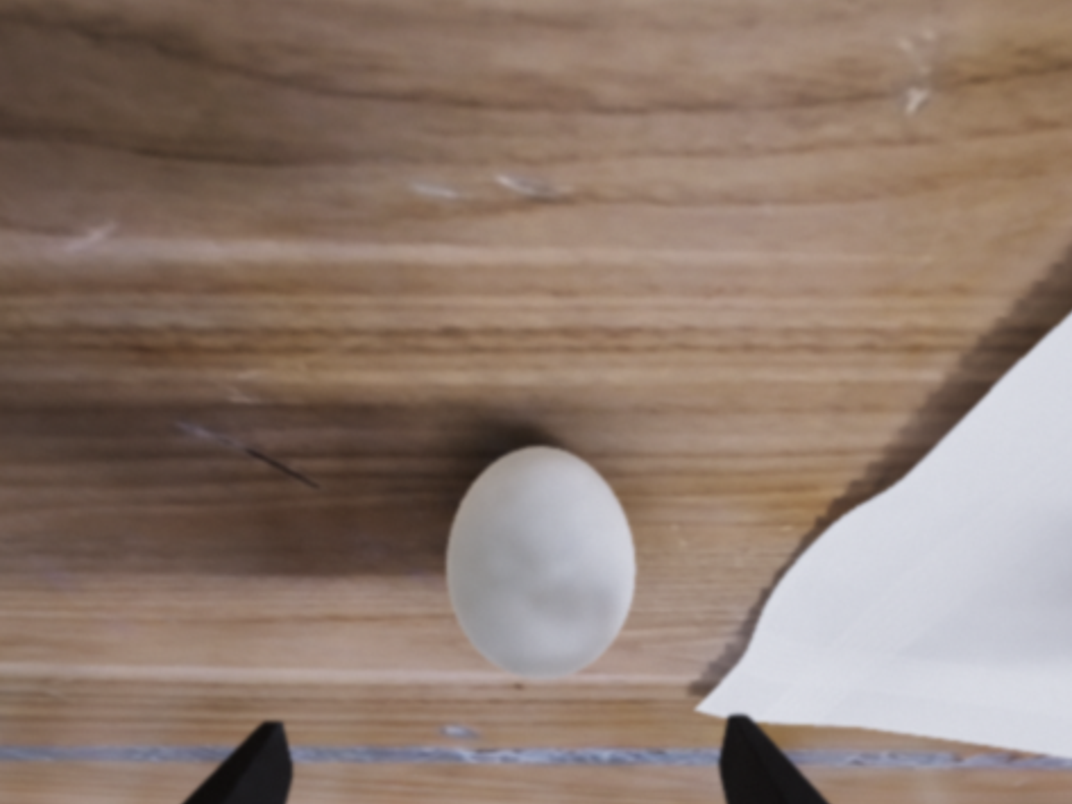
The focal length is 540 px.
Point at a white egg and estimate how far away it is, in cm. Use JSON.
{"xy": [515, 546], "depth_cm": 10.7}
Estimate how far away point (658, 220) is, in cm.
10.2
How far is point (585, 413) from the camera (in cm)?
13.1
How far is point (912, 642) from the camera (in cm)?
18.9
